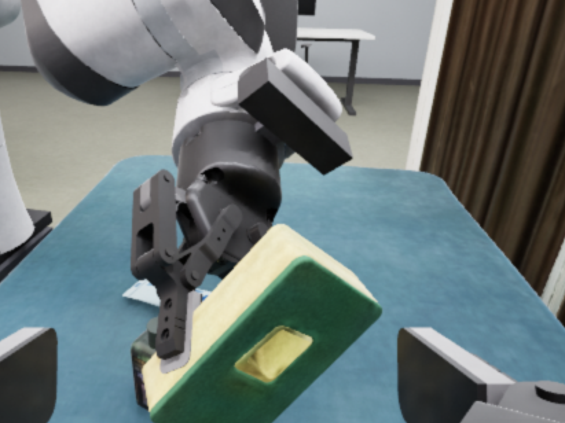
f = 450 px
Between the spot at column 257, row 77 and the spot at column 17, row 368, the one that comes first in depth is the spot at column 17, row 368.
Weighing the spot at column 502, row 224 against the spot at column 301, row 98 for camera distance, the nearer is the spot at column 301, row 98.
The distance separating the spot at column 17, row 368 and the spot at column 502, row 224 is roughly 129.3 centimetres.
